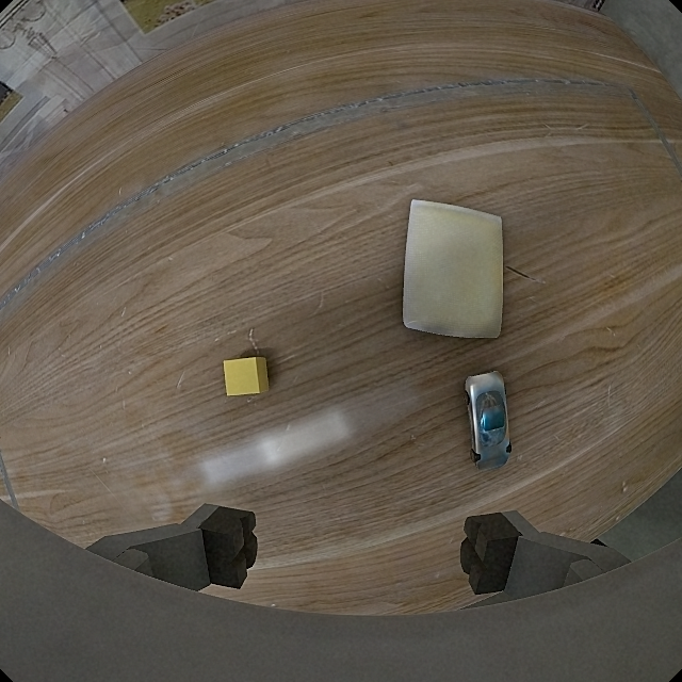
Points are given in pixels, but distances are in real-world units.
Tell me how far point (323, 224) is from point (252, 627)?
252mm

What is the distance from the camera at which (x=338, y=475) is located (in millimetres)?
232

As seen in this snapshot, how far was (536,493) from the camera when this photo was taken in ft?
0.727

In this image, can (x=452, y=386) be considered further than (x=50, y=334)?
No

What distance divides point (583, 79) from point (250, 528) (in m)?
0.554

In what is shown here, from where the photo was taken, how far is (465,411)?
0.755 ft

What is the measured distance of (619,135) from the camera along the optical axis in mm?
238

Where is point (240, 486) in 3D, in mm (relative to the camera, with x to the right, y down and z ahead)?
(-81, 116, 235)

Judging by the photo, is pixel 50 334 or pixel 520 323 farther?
pixel 50 334

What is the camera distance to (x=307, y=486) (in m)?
0.232

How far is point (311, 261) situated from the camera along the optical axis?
0.799 ft

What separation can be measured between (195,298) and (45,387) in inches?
8.78

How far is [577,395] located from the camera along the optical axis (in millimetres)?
225

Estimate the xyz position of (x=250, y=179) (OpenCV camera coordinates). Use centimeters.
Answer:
(-7.8, -14.0, 25.1)

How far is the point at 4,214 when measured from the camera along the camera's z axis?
0.276 m

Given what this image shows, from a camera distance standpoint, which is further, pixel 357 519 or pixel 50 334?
pixel 50 334

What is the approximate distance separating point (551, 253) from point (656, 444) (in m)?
0.239
